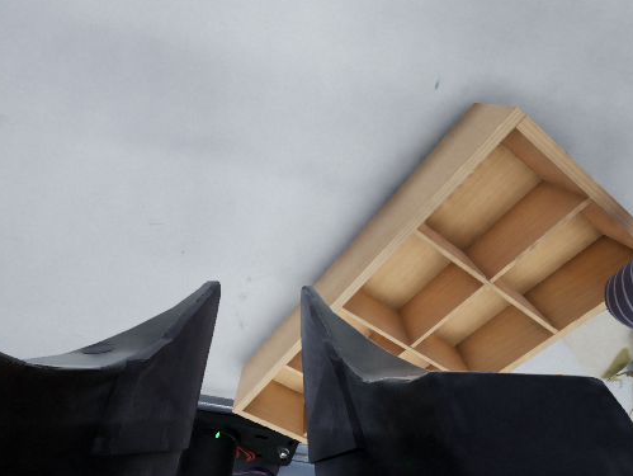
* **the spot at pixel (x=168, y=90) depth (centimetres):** 21
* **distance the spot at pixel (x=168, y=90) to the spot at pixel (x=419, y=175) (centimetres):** 18
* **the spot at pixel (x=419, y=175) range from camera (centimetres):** 23
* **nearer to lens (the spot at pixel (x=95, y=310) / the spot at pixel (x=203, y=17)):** spot at pixel (x=203, y=17)
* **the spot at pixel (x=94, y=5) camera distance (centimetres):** 18
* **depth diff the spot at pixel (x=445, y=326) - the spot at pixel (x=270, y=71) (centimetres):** 9
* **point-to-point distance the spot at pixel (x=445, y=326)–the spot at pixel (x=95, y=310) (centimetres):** 33
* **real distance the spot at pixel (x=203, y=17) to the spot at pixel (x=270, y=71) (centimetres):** 5
